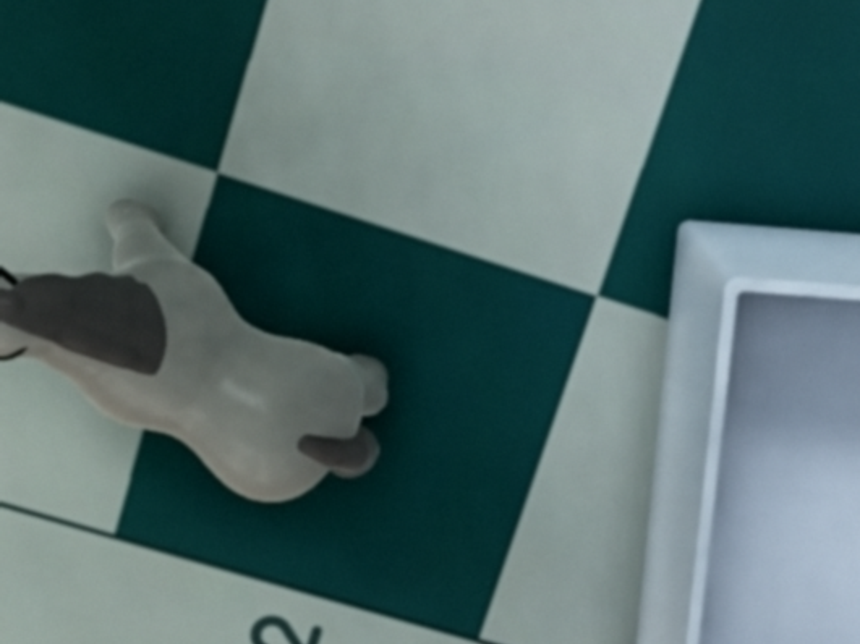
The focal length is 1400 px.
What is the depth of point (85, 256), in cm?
20.2
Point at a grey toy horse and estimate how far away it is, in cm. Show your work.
Pixel: (292, 424)
Edge pixels: (59, 273), (378, 452)
Span in pixels = √((378 − 59)² + (452 − 273)²) = 366 px
Actual span ≈ 4.5 cm
Depth = focal length × actual span ÷ span in pixels = 1400 × 4.5 ÷ 366 = 17.2 cm
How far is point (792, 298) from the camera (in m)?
0.21
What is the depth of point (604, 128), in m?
0.20
